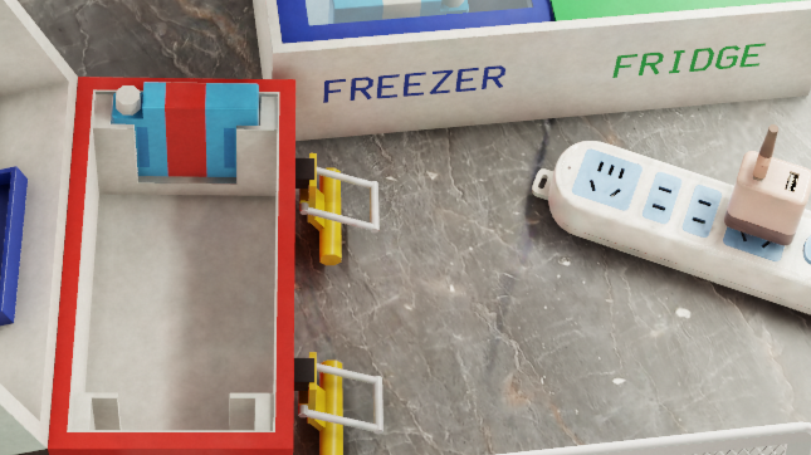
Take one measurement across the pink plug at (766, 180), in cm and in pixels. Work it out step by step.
Actual size ≈ 4.0 cm
Opposite edges: (739, 172), (809, 195)
Apparent size = √((809 − 739)² + (195 − 172)²) = 74 px
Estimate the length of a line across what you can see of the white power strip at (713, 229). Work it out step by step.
Actual size ≈ 5.6 cm
Opposite edges: (698, 276), (729, 184)
Apparent size = √((729 − 698)² + (276 − 184)²) = 97 px
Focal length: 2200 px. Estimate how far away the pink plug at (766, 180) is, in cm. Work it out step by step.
Distance = focal length × actual size / apparent size = 2200 × 4.0 / 74 = 118.9 cm
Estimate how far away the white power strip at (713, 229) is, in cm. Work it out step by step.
Distance = focal length × actual size / apparent size = 2200 × 5.6 / 97 = 127.0 cm
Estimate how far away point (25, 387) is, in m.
1.101
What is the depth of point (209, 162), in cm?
124.7
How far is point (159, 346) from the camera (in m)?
1.205
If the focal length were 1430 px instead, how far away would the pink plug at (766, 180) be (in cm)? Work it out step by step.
Distance = focal length × actual size / apparent size = 1430 × 4.0 / 74 = 77.3 cm
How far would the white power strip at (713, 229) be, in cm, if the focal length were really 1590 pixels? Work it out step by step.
Distance = focal length × actual size / apparent size = 1590 × 5.6 / 97 = 91.8 cm
